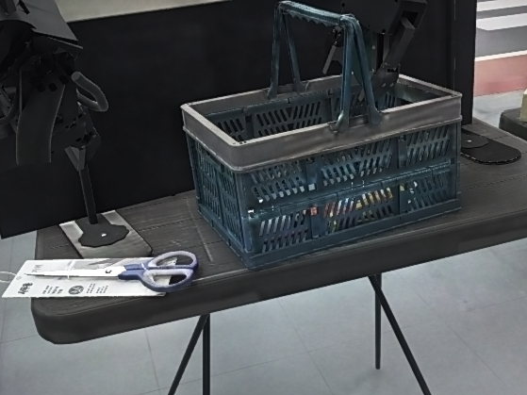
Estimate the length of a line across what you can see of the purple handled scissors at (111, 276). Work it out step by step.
Actual size ~ 22.4 cm
Edges: (7, 283), (194, 271)
Size in pixels = sqrt((194 - 7)**2 + (283 - 271)**2) = 187 px
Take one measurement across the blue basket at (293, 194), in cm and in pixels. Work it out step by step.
Actual size ~ 33.1 cm
Edges: (189, 158), (439, 86)
Size in pixels = sqrt((439 - 189)**2 + (158 - 86)**2) = 260 px
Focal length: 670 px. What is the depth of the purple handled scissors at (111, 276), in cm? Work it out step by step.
Distance = focal length * actual size / size in pixels = 670 * 22.4 / 187 = 80.3 cm
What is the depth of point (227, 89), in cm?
95.8
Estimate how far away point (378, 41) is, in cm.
76.4
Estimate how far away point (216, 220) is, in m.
0.855
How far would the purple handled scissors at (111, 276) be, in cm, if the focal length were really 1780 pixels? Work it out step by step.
Distance = focal length * actual size / size in pixels = 1780 * 22.4 / 187 = 213.2 cm
